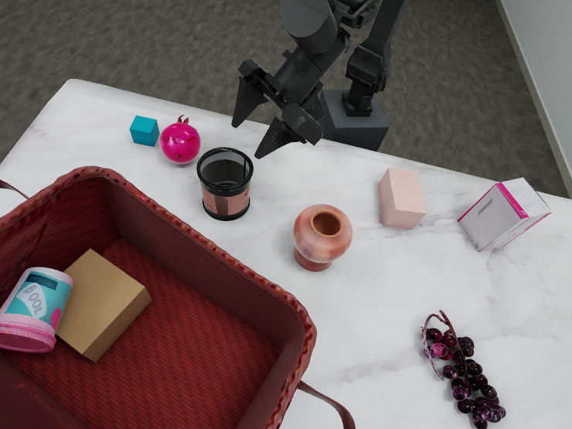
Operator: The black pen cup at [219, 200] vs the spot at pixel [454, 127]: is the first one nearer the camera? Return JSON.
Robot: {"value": true}
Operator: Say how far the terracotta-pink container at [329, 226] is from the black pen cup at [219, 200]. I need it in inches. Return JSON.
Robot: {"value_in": 7.5}
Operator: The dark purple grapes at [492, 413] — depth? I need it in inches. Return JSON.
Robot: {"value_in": 18.9}
